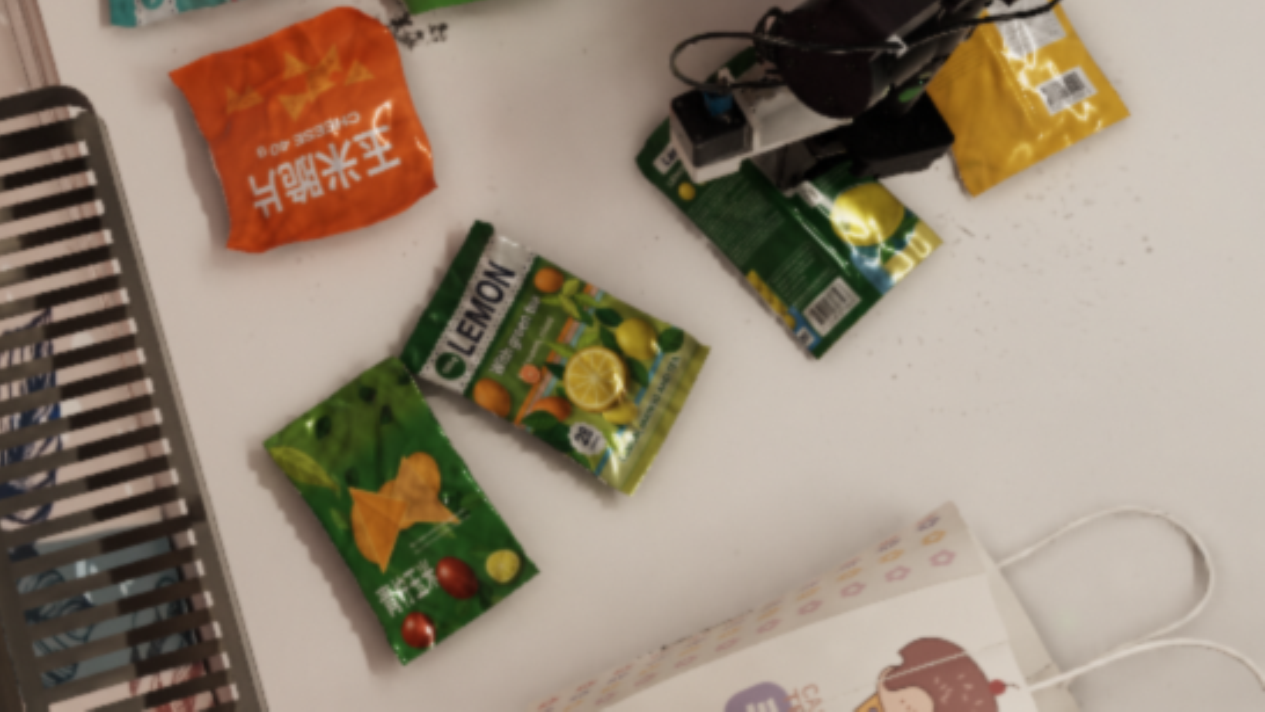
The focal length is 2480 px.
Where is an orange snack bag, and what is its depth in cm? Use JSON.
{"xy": [288, 131], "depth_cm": 143.9}
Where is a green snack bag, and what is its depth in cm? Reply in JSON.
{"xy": [536, 311], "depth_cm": 142.0}
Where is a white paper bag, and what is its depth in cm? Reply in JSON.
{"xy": [916, 645], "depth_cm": 121.6}
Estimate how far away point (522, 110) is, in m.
1.456
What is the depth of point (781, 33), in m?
1.206
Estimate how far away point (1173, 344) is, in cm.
137.6
